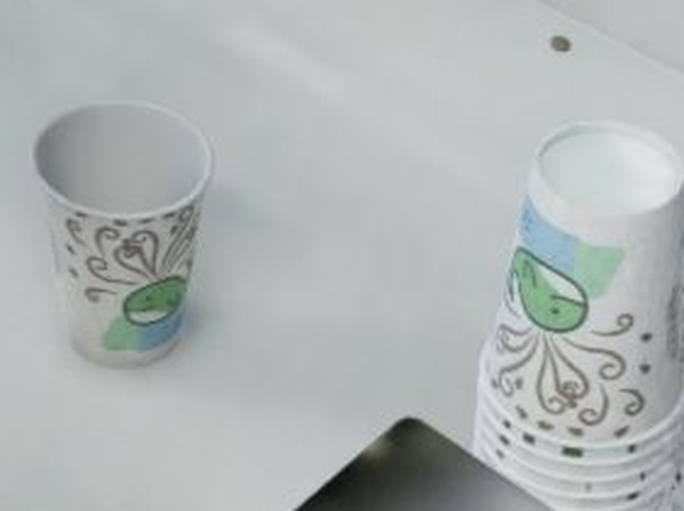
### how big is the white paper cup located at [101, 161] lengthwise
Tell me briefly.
At its longest, the white paper cup located at [101, 161] measures roughly 0.14 m.

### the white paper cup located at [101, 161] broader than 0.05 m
yes

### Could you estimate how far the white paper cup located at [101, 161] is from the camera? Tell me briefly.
The range from the camera to the white paper cup located at [101, 161] is 1.46 m.

